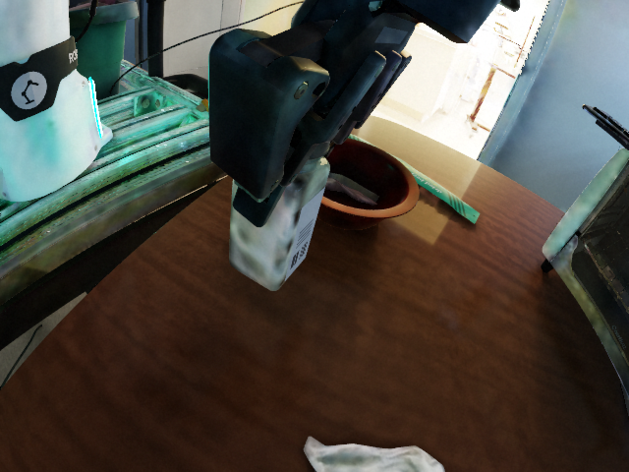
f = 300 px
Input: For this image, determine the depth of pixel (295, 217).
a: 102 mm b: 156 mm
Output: b
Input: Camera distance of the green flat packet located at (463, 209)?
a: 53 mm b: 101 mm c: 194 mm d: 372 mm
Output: d
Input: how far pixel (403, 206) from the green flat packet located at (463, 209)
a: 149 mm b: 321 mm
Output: a
